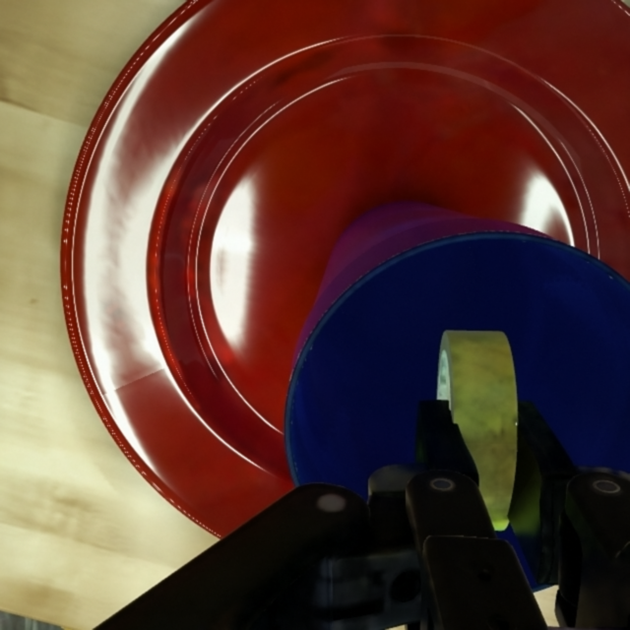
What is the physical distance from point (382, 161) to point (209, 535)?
186mm

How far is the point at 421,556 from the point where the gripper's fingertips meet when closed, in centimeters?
6.8

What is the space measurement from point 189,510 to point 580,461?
17.4cm

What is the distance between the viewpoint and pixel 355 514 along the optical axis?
0.112 metres

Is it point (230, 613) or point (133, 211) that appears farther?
point (133, 211)

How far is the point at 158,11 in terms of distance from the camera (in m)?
0.284

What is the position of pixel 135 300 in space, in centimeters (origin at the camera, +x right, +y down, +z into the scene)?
(-7.1, -0.6, 29.5)

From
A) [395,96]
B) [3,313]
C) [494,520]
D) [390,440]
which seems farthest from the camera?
[3,313]

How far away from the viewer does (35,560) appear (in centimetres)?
34.6

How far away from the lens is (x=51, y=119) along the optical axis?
294 mm

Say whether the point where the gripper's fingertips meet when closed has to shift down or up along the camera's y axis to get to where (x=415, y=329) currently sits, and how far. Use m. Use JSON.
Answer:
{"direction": "up", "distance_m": 0.023}

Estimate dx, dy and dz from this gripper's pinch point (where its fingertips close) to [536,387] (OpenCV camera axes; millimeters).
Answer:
(34, -6, 66)

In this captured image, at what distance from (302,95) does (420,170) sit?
0.055 meters

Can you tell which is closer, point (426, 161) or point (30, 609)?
point (426, 161)

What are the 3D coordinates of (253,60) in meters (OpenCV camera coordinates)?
(-0.023, -0.093, 0.272)

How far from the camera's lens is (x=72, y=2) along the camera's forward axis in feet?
0.927

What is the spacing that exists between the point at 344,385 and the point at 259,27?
131 mm

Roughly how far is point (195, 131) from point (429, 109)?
9.1cm

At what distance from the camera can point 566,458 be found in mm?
136

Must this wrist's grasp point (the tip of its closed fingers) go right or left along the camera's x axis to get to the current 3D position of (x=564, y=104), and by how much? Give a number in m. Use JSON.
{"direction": "right", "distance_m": 0.059}

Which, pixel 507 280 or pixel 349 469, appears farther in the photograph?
pixel 507 280

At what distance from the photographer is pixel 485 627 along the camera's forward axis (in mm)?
81

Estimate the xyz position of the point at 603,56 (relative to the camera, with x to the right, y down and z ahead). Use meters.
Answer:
(0.104, -0.093, 0.268)

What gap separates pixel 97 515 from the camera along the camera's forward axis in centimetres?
34.0

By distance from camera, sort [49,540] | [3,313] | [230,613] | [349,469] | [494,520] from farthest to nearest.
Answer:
[49,540] > [3,313] > [349,469] > [494,520] > [230,613]

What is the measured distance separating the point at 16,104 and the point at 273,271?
0.120 metres

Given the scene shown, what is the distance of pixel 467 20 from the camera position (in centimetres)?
26.8
